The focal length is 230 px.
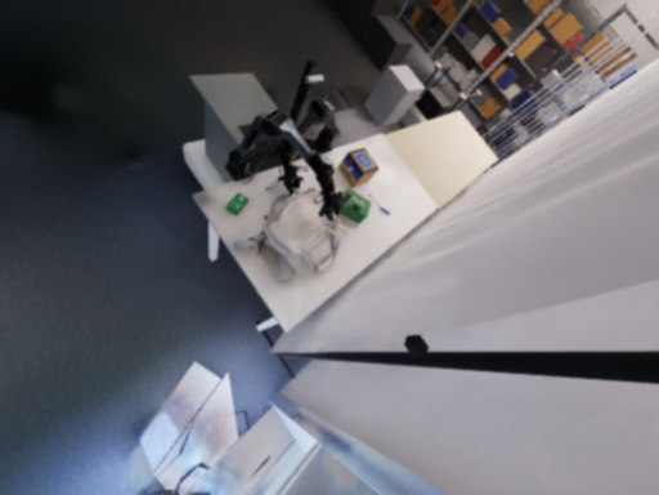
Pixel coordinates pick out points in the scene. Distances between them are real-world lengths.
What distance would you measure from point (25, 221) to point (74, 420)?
1131 millimetres

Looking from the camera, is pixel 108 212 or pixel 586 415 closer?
pixel 586 415

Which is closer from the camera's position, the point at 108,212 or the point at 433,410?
the point at 433,410

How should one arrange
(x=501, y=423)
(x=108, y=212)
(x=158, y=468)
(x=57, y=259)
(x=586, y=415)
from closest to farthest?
(x=586, y=415) → (x=501, y=423) → (x=158, y=468) → (x=57, y=259) → (x=108, y=212)

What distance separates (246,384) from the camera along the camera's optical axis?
1.503 meters

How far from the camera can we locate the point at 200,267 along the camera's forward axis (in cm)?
164.1

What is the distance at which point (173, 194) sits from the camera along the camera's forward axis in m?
1.748

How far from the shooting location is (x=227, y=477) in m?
1.262

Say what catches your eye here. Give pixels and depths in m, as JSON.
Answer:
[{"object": "cream bag", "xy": [294, 246], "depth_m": 1.015}]

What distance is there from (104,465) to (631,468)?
73.79 inches

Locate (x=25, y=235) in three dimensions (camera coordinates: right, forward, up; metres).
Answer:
(-1.715, 1.321, 0.069)

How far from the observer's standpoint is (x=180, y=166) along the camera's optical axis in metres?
1.849

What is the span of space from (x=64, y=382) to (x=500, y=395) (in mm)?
1878

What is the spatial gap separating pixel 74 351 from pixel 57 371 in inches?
3.95

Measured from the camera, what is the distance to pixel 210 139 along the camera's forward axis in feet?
4.987

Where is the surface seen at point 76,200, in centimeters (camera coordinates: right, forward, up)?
(-159.8, 148.2, 29.7)

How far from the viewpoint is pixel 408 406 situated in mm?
712

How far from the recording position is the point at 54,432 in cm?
111.2
